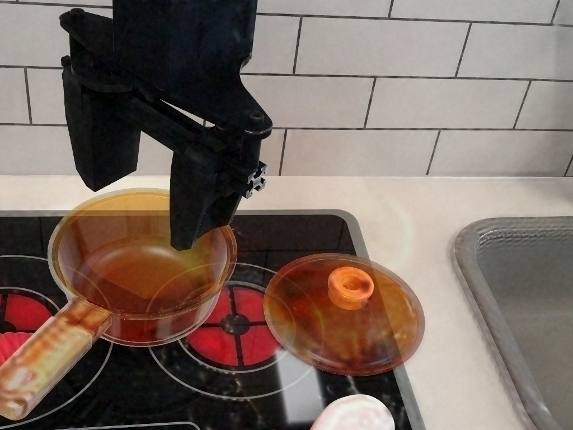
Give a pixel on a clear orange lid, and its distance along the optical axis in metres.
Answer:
(340, 326), 0.402 metres

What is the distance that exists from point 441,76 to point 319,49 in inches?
3.11

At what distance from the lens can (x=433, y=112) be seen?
0.50 metres

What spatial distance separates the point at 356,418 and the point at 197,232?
11.8cm

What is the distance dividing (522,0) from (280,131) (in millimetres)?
158

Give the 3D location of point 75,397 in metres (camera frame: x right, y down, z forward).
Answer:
(-0.095, 0.082, 0.365)

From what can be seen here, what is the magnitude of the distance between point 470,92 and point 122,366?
0.27 m

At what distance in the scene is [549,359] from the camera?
1.659 feet

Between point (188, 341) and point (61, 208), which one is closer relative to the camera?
point (188, 341)

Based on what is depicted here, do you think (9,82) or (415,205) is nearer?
(9,82)

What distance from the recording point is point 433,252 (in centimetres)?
47.7

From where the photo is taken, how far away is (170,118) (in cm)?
30.2

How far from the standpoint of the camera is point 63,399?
0.36 meters

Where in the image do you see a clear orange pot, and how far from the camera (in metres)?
(103,246), 0.425 metres

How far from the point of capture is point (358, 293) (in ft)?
1.33

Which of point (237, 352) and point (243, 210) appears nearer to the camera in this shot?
point (237, 352)

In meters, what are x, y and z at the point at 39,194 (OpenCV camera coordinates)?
(-0.144, -0.012, 0.474)

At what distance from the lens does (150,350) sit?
39.0cm

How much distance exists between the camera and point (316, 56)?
1.520 ft
